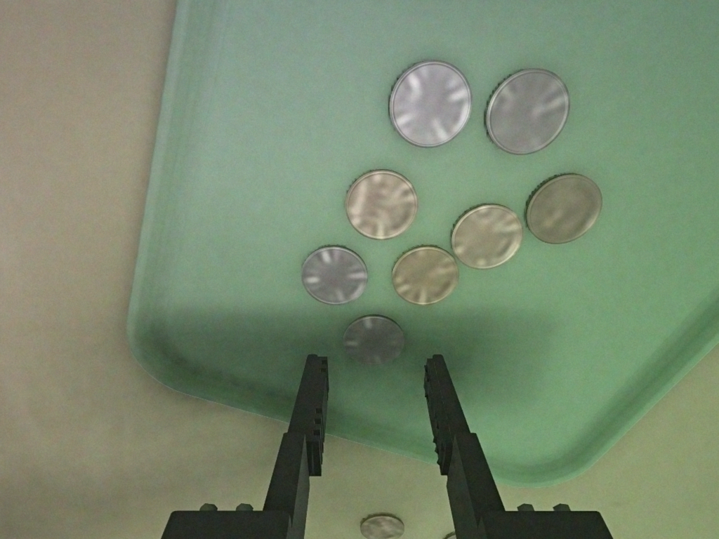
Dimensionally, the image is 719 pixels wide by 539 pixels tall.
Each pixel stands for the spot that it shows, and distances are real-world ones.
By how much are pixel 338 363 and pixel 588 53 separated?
134mm

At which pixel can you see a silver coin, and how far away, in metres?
(364, 335), 0.157 metres

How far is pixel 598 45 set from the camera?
0.113 metres

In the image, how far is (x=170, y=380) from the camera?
163 millimetres

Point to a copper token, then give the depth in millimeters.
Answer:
(375, 207), 133 millimeters

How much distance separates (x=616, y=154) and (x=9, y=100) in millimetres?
187

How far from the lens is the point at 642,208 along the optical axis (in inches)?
5.29

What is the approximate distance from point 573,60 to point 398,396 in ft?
0.447

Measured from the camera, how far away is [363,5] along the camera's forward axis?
0.109m

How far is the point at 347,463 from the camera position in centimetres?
19.9

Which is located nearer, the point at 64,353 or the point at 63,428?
the point at 64,353

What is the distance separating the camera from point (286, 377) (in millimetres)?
171

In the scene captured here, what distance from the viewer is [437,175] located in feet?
0.427

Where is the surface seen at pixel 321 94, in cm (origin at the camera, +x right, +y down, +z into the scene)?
(-1.1, -5.2, 12.0)

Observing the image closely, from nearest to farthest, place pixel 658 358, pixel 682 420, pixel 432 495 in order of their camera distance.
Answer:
pixel 658 358 < pixel 682 420 < pixel 432 495

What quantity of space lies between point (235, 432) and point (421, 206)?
0.137 m

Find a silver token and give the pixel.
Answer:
(420, 104)

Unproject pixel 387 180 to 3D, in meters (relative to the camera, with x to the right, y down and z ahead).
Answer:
(0.009, -0.028, 0.129)

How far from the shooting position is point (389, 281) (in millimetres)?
149
